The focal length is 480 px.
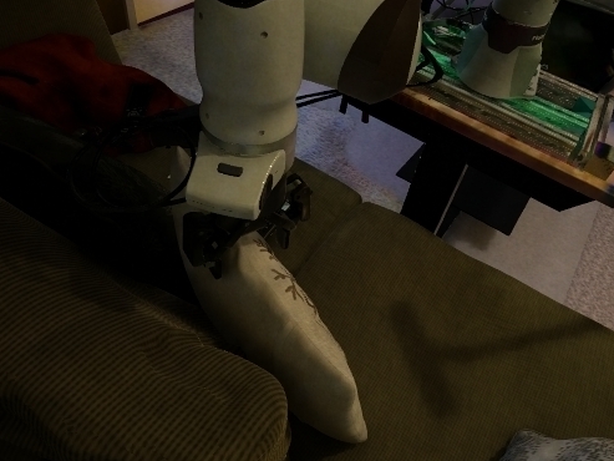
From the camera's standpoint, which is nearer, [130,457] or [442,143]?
[130,457]

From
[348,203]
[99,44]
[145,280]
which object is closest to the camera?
[145,280]

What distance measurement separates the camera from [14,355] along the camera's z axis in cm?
45.6

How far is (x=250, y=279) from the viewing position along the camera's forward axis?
0.56 m

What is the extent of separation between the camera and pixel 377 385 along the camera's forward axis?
0.90m

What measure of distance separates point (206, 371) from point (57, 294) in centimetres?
17.1

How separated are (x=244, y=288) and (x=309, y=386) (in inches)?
5.25

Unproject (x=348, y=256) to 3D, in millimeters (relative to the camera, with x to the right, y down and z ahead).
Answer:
(91, 56, 1057)

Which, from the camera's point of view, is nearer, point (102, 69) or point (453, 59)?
point (453, 59)

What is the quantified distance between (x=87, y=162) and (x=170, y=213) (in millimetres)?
167

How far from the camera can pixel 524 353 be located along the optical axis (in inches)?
37.80

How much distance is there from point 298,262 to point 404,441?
43.7 centimetres

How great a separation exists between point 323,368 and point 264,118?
0.819ft

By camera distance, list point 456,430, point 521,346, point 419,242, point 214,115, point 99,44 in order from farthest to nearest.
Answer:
point 99,44 → point 419,242 → point 521,346 → point 456,430 → point 214,115

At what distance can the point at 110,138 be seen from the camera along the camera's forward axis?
1.585 ft

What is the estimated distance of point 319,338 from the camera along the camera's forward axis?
51.6 cm

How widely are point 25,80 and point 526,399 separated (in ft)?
4.12

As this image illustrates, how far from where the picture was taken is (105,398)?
1.433ft

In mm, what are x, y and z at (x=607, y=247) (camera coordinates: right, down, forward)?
(1143, 64, 1759)

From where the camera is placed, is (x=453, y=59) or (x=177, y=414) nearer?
(x=177, y=414)

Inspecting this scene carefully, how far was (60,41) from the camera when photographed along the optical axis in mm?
1216

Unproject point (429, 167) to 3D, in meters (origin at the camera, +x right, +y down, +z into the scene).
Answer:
(0.277, -0.142, 1.077)

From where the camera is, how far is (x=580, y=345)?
3.207ft
